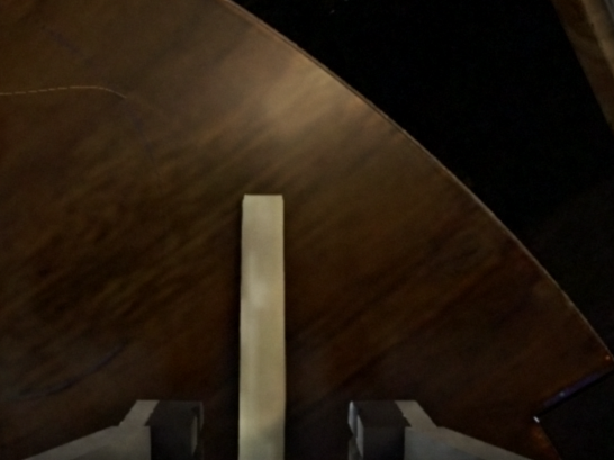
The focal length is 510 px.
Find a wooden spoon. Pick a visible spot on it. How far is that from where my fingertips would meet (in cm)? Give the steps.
Where the fingertips would meet: at (276, 429), depth ≈ 12.0 cm
Wooden spoon: at (254, 298), depth ≈ 12.3 cm
Forward = object depth − fingertip depth = 12.3 − 12.0 = 0.3 cm
Right of the fingertips ≈ -0.5 cm
Down from the fingertips ≈ -3.1 cm
Total distance = √(forward² + right² + down²) = √(0.3² + (-0.5)² + (-3.1)²) = 3.2 cm
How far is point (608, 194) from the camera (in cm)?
120.3
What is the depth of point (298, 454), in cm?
13.8
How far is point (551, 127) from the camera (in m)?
1.166
